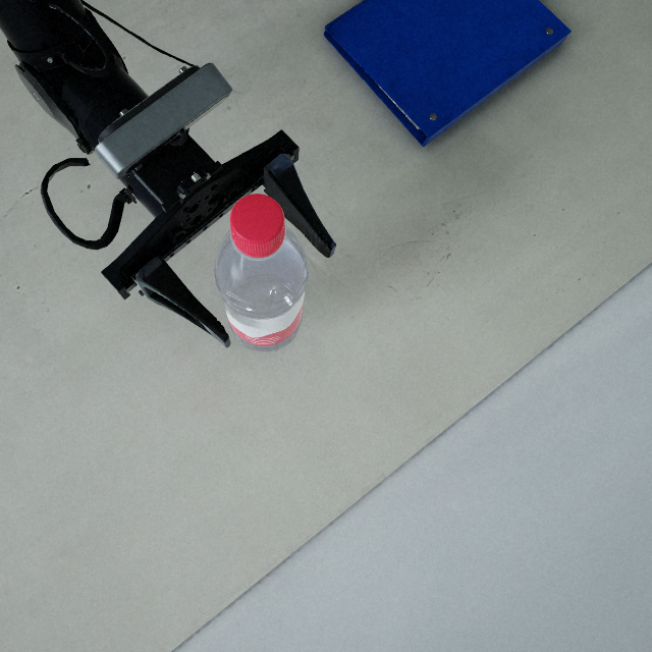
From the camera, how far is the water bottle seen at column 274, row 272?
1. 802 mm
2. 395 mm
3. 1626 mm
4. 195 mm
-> 2
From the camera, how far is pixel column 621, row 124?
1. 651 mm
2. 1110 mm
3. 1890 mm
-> 1
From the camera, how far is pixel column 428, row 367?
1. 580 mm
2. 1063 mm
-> 1
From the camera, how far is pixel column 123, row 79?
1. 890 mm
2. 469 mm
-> 2
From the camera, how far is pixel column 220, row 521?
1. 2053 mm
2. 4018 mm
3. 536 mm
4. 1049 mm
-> 3
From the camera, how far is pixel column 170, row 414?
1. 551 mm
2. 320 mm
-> 1
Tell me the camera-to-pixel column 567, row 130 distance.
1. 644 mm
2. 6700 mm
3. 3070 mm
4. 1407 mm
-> 1
